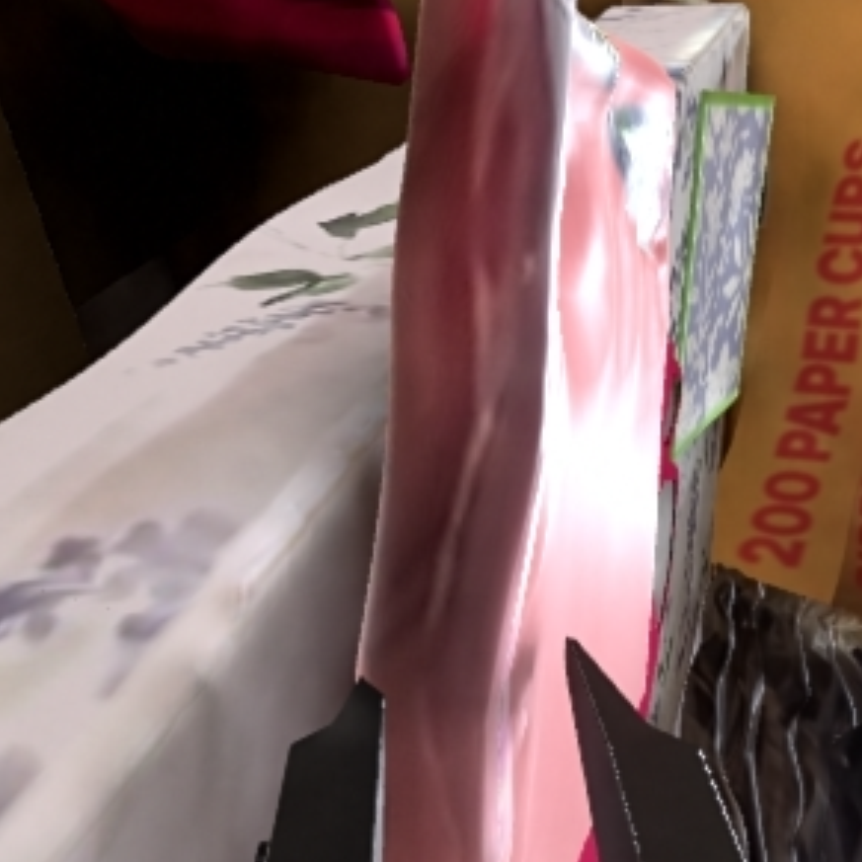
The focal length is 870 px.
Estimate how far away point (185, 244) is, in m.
1.075
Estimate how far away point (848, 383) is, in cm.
65.3
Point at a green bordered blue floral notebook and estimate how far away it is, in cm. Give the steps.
Position in the image: (744, 161)
Endpoints: (703, 429), (737, 91)
Apparent size = sqrt((737 - 703)^2 + (429 - 91)^2) = 340 px
Physical size: about 20.8 cm
Distance = focal length * physical size / apparent size = 870 * 20.8 / 340 = 53.2 cm
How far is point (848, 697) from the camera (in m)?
0.694
